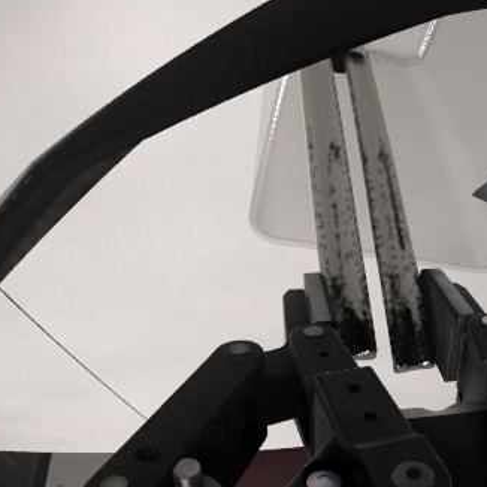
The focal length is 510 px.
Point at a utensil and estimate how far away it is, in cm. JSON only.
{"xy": [416, 339], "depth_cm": 14.9}
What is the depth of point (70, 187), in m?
0.033
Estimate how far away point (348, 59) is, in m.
0.208
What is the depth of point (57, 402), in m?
0.700
